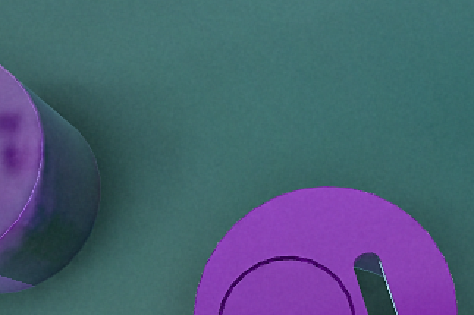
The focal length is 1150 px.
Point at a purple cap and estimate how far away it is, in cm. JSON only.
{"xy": [272, 260], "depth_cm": 12.2}
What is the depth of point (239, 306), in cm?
11.9
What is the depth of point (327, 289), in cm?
12.0
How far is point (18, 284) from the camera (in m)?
0.156
